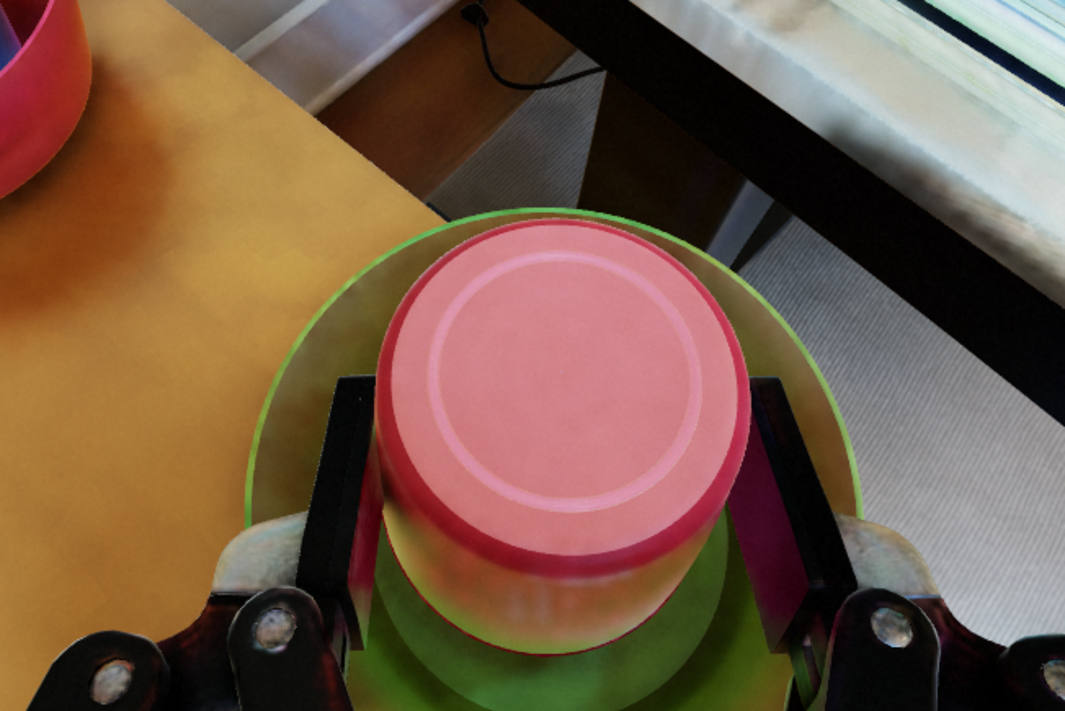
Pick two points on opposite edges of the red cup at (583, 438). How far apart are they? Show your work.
Actual size ≈ 5.2 cm
Edges: (375, 438), (747, 438)
Apparent size = 747 - 375 = 372 px
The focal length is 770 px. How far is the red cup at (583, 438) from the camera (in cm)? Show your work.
Depth = focal length * actual size / apparent size = 770 * 5.2 / 372 = 10.8 cm
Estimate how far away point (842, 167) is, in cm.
34.0
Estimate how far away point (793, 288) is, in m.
1.066
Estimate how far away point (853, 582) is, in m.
0.102
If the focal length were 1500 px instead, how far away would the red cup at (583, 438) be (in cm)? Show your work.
Depth = focal length * actual size / apparent size = 1500 * 5.2 / 372 = 21.0 cm
